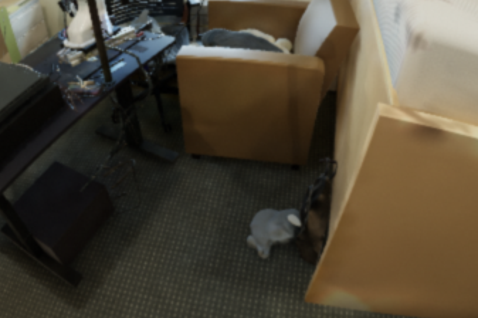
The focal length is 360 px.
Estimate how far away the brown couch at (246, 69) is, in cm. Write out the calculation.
True span ~ 68.6 cm
Edge pixels: (176, 61), (333, 79)
Span in pixels = sqrt((333 - 176)**2 + (79 - 61)**2) = 158 px
Depth = focal length * true span / span in pixels = 360 * 68.6 / 158 = 156.3 cm
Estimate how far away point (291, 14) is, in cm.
188.5
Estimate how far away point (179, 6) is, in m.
1.94
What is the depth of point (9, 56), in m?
1.77
